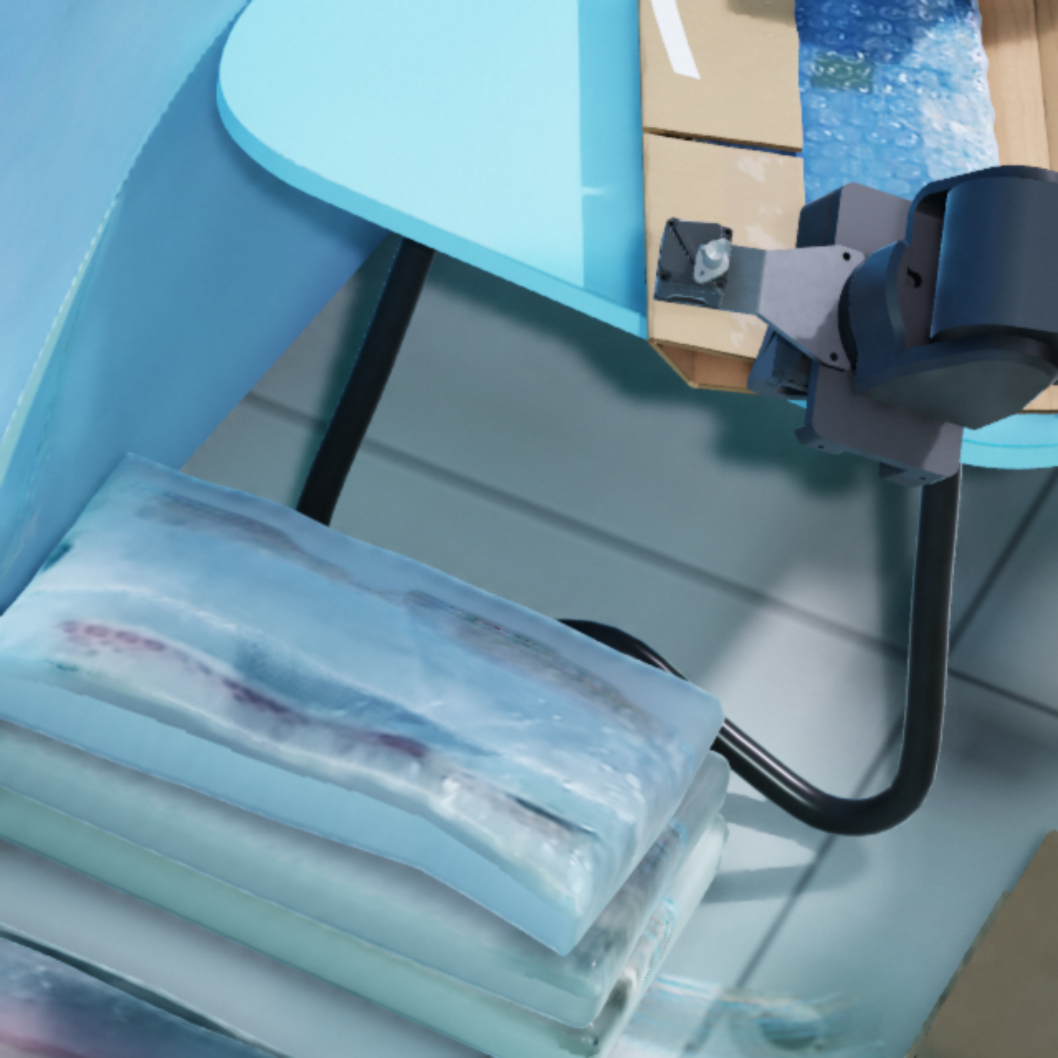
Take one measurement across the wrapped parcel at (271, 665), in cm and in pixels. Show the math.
Actual size ≈ 27.6 cm
Edges: (39, 568), (662, 830)
Size in the image = √((662 - 39)² + (830 - 568)²) = 676 px
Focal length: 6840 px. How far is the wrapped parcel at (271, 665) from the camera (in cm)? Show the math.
Distance from the camera = focal length · actual size / size in the image = 6840 · 27.6 / 676 = 279.3 cm
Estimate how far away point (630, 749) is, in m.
2.72
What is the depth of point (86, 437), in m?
2.83
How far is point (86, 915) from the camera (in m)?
2.75
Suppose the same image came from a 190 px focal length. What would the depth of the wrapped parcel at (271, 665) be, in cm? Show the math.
Distance from the camera = focal length · actual size / size in the image = 190 · 27.6 / 676 = 7.8 cm
